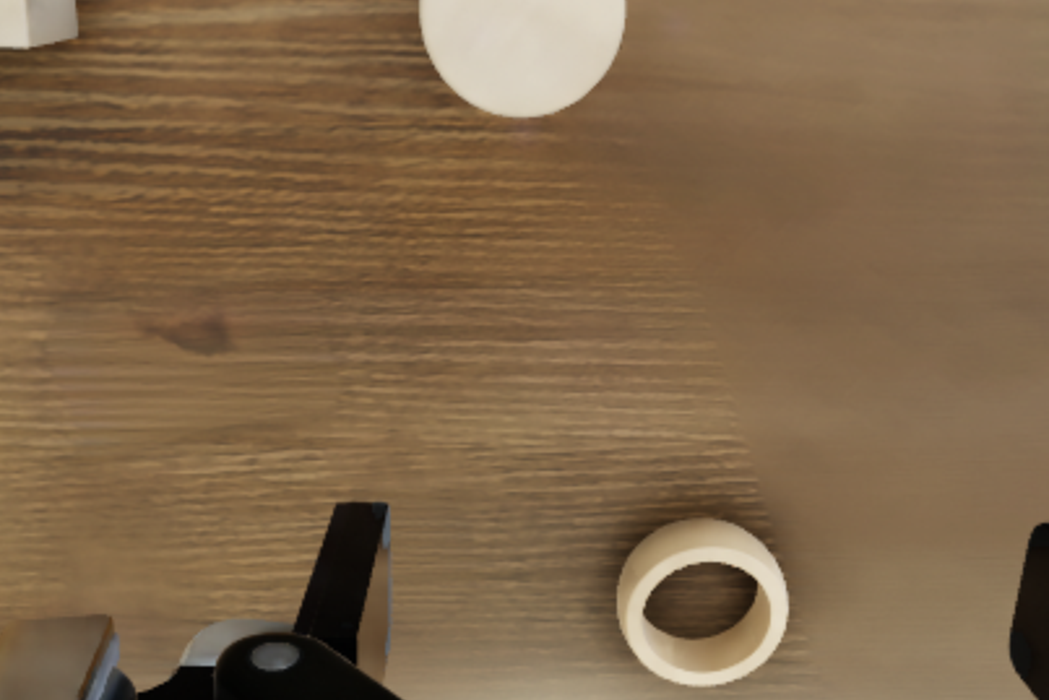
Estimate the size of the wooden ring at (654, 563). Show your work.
Real span ≈ 4.3 cm
Opposite edges: (640, 541), (762, 663)
Span in pixels = sqrt((762 - 640)^2 + (663 - 541)^2) = 173 px
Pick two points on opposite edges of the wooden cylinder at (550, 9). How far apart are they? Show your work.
Real span ≈ 2.9 cm
Opposite edges: (419, 9), (624, 9)
Span in pixels = 624 - 419 = 205 px
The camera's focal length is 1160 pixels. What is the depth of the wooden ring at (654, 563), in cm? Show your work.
Distance from the camera = focal length * real span / span in pixels = 1160 * 4.3 / 173 = 28.8 cm
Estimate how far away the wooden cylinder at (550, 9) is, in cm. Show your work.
Distance from the camera = focal length * real span / span in pixels = 1160 * 2.9 / 205 = 16.4 cm
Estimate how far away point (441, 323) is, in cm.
27.7
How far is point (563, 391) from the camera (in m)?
0.28
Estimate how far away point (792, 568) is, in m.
0.30
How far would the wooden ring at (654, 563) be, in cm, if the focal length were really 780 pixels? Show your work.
Distance from the camera = focal length * real span / span in pixels = 780 * 4.3 / 173 = 19.4 cm
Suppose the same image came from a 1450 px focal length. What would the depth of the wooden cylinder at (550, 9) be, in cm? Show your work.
Distance from the camera = focal length * real span / span in pixels = 1450 * 2.9 / 205 = 20.5 cm
